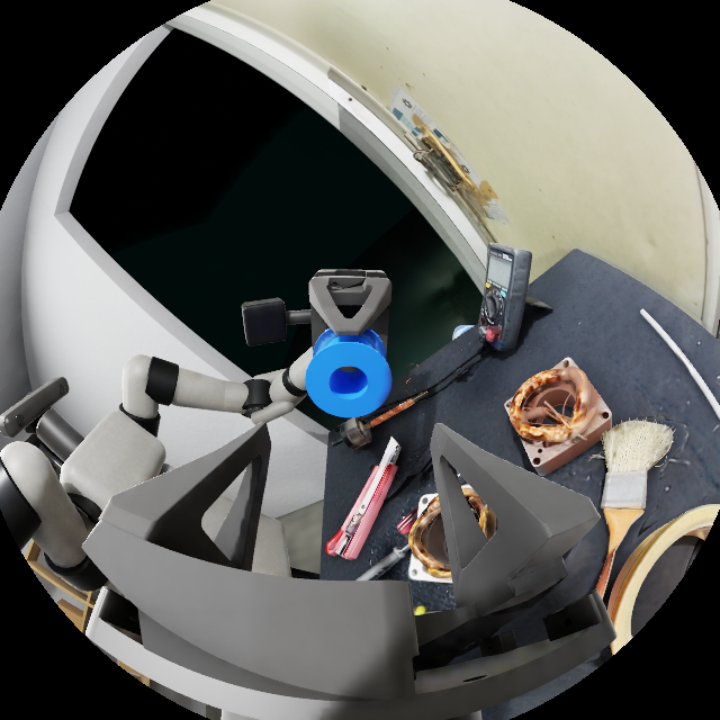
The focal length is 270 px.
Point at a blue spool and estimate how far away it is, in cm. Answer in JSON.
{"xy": [372, 379], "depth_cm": 15.3}
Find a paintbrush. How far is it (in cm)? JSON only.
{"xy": [624, 461], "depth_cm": 11.9}
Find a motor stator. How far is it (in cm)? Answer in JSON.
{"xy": [592, 417], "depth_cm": 14.4}
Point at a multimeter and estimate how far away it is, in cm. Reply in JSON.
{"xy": [497, 289], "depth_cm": 27.0}
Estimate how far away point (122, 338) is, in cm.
84.4
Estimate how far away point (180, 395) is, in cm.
43.2
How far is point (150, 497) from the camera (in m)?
0.044
